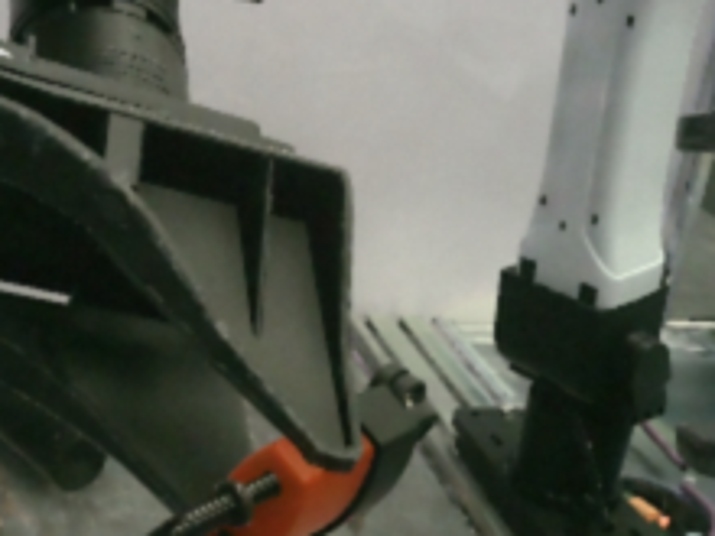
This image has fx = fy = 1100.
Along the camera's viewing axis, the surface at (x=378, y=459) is 0.264 m out.
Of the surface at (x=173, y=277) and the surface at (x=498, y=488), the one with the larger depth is the surface at (x=498, y=488).
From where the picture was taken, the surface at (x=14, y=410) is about 0.648 m away.
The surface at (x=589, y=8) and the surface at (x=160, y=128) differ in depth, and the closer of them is the surface at (x=160, y=128).
